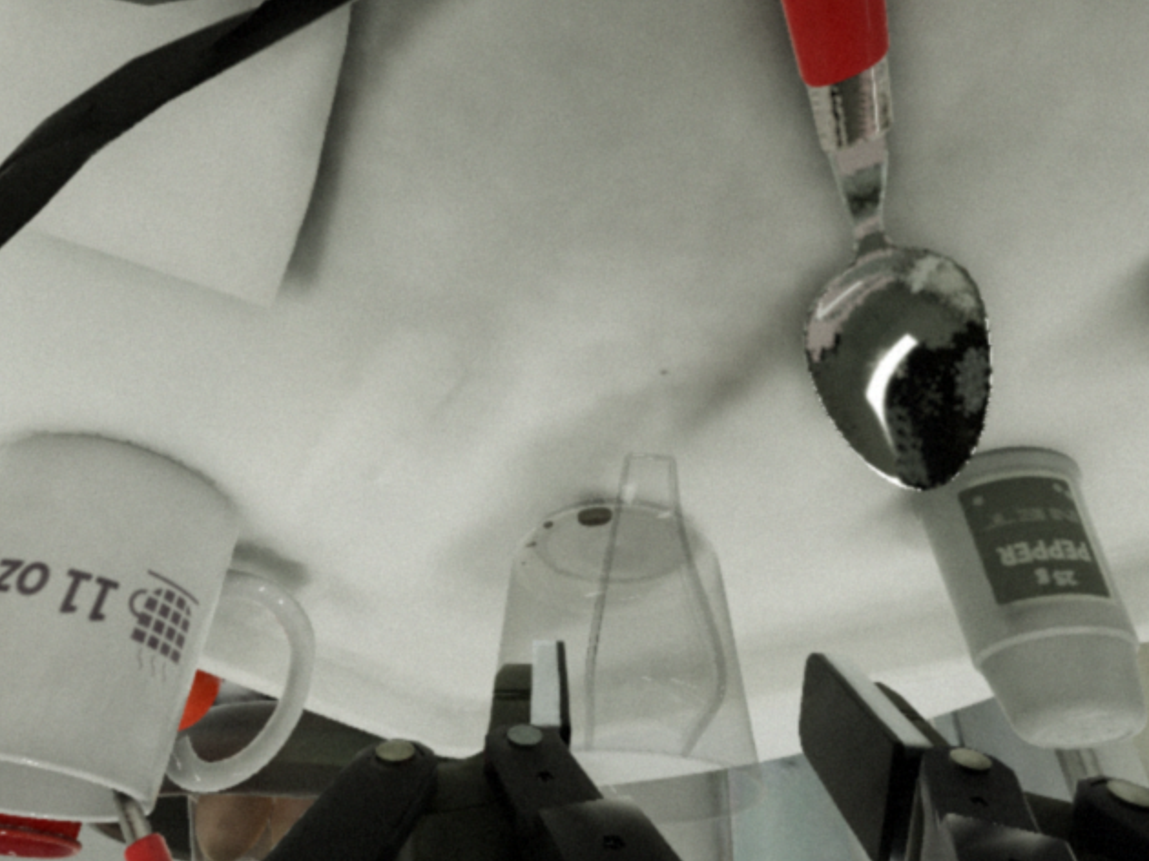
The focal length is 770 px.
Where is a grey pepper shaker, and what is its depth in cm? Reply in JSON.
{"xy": [1038, 635], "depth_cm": 19.1}
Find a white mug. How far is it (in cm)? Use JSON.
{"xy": [82, 681], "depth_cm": 20.3}
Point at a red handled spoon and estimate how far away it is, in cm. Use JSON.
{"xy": [921, 309], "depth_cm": 17.5}
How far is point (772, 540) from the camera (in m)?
0.265
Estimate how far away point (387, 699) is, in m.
0.387
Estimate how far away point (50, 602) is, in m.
0.207
